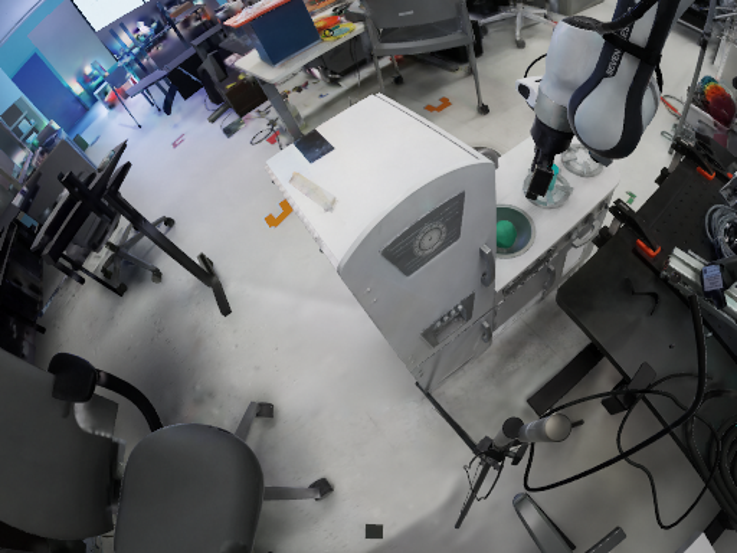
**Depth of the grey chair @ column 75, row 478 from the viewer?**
63.5 centimetres

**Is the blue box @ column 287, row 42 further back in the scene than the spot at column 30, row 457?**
yes

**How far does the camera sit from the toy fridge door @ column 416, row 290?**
55.5 centimetres

